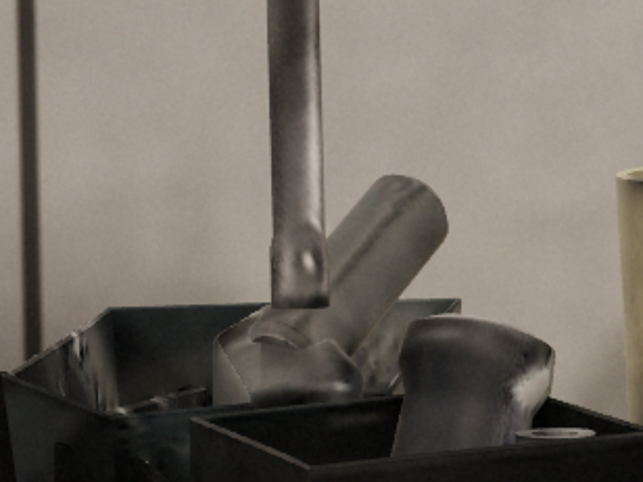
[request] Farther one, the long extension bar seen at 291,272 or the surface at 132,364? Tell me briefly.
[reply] Looks like the surface at 132,364.
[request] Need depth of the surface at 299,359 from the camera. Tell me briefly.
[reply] 63.3 cm or so.
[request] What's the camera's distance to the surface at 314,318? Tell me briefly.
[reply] 63.9 cm from the camera.
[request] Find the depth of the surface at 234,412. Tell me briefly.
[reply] It's 62.7 cm away.
